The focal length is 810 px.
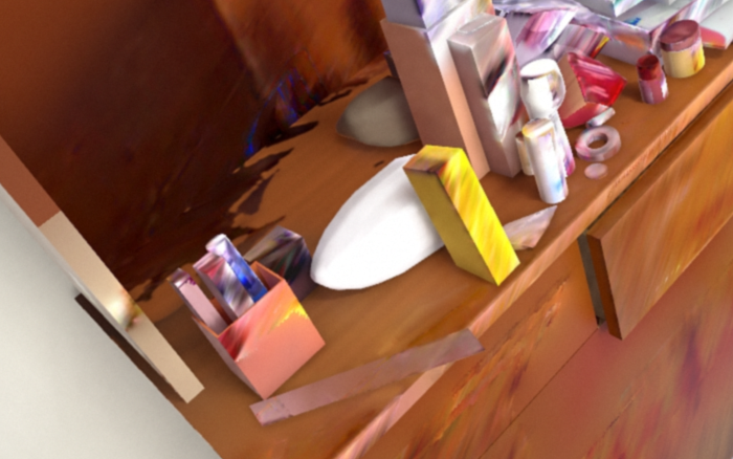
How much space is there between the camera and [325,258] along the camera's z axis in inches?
31.84

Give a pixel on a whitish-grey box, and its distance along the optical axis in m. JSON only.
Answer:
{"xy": [489, 70], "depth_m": 0.793}

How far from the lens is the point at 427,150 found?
75.2cm

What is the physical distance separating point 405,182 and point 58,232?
331 mm

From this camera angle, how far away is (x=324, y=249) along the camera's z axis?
814mm

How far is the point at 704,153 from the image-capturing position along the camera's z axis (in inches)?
34.77

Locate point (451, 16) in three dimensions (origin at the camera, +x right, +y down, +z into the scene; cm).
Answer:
(8.2, -20.6, 78.4)

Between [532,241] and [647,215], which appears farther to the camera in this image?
[647,215]

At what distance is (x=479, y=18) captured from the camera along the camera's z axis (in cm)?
79.7

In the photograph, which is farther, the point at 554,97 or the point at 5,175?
the point at 554,97

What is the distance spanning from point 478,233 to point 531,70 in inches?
6.66

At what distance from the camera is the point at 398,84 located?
95.4cm

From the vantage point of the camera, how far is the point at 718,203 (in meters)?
0.949

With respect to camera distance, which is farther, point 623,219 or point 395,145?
point 395,145

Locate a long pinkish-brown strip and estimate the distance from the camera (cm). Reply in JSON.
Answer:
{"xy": [337, 391], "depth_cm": 74.6}

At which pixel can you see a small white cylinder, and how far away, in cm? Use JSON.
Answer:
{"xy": [543, 147], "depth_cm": 77.6}

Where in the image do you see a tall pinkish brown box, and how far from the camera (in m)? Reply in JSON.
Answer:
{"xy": [440, 97], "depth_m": 0.834}

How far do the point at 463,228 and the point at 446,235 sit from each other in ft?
0.124

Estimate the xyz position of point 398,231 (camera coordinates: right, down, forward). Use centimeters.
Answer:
(3.1, 0.2, 79.6)

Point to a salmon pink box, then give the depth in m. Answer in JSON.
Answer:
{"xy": [283, 335], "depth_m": 0.759}

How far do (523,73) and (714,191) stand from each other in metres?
0.310

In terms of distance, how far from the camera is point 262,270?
0.775 meters
